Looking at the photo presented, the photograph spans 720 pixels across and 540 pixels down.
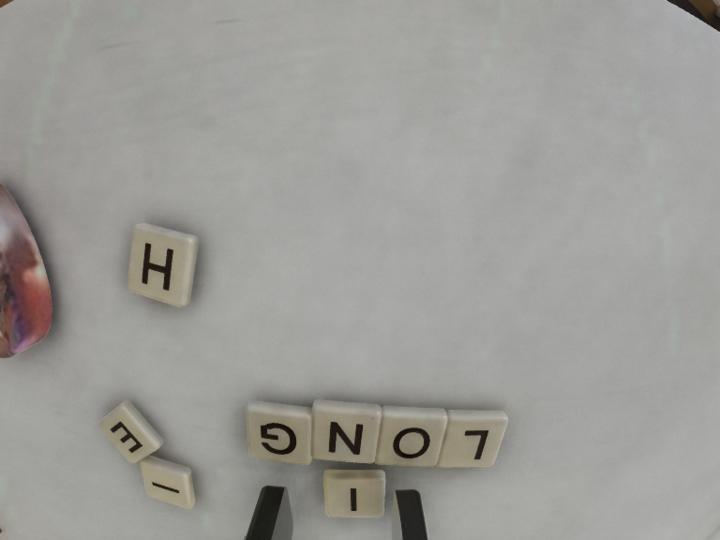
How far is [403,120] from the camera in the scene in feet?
0.28

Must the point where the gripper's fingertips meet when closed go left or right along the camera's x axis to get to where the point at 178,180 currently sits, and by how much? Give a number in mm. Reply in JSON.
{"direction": "left", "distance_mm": 42}

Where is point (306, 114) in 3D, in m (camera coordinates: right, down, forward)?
(-0.013, -0.038, 0.086)

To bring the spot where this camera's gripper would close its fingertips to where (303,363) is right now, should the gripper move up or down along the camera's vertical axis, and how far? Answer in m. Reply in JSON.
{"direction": "up", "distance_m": 0.048}

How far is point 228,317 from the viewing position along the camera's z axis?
0.316 feet

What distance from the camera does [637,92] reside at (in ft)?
0.27

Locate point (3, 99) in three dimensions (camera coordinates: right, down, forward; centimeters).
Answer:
(-13.3, -6.3, 8.2)

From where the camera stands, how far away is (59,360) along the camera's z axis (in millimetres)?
101

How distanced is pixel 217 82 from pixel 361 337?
3.07 inches

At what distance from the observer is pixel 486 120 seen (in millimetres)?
86

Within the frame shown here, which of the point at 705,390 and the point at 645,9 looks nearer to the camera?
the point at 645,9

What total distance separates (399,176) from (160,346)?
0.273 feet

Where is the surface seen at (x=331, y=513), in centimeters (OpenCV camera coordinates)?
(-0.9, 8.0, 10.4)

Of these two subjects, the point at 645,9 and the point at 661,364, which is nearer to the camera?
the point at 645,9

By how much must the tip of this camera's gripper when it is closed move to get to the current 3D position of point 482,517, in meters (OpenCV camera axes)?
(0.052, 0.018, 0.013)

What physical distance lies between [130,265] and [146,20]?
0.239ft

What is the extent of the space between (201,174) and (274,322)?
0.143ft

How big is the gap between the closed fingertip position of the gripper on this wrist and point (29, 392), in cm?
13.2

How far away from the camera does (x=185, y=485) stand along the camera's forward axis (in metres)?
0.10

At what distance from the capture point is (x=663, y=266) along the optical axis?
9.2 cm

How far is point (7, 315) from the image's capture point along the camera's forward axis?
0.253 feet

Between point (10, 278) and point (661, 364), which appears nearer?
point (10, 278)

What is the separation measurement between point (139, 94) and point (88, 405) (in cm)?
10.7

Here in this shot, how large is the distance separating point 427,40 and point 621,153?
64 mm

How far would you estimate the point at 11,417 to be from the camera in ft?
0.35
